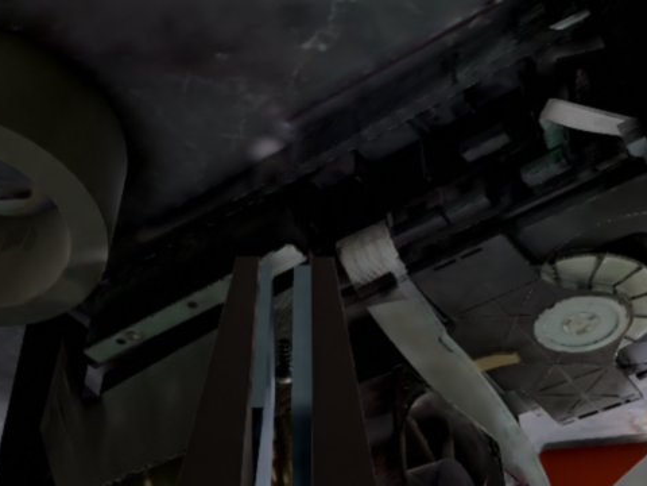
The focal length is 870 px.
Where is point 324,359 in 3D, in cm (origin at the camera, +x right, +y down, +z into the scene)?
(0.0, 1.8, 13.4)

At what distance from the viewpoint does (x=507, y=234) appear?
1.047 feet

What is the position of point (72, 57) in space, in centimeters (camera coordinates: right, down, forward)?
(-9.9, -7.3, 34.3)

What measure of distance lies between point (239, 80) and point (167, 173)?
6.2 cm

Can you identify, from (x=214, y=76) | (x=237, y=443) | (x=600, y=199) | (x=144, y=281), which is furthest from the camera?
(x=144, y=281)

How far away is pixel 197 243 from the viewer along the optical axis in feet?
1.29

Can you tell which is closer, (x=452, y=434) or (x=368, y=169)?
(x=452, y=434)

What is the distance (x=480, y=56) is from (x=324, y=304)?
8.06 inches

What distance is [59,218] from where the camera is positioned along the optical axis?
39.5 centimetres

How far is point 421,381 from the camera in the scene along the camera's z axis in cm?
30.9

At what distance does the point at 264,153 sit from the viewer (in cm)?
38.0

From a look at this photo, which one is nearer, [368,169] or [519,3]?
[519,3]

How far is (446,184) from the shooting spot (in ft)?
1.09

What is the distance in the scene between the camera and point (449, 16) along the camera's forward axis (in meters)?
0.33

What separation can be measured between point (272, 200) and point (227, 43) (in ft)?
0.23

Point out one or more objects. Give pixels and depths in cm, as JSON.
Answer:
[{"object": "screw", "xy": [285, 377], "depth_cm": 16.7}, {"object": "large tape roll", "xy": [38, 277], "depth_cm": 37.4}]

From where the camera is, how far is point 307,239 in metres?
0.36

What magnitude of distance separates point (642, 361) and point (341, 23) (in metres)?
0.19
